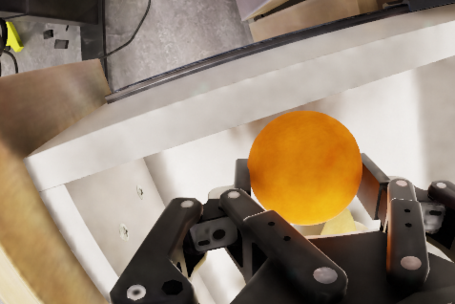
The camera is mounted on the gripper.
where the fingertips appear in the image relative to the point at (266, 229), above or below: above
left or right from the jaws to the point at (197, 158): left
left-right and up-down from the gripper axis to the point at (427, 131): 4.3 in right / 0.3 in up
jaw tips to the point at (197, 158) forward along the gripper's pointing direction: 0.9 in
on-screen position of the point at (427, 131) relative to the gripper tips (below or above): above
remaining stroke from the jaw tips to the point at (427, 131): 1.5 in
